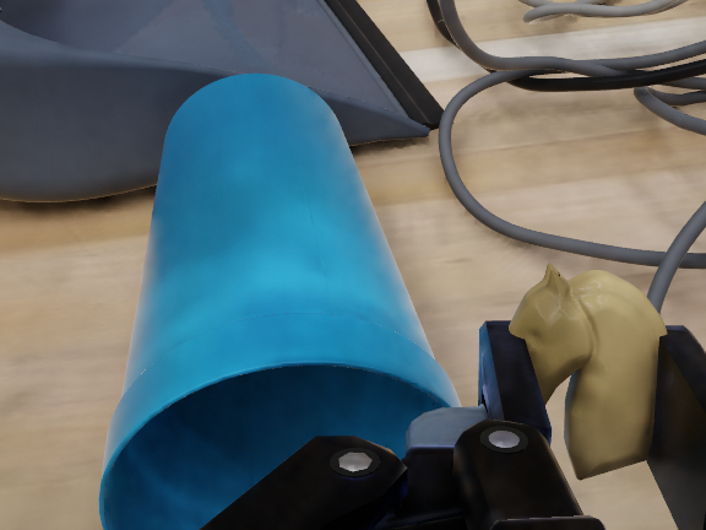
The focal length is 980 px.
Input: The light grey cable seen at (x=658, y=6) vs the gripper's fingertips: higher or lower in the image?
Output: higher
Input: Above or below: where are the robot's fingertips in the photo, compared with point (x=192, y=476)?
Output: above
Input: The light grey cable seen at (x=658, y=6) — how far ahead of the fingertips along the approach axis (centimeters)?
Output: 25.7 cm
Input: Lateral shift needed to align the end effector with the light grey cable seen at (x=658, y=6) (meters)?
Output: 0.075 m right
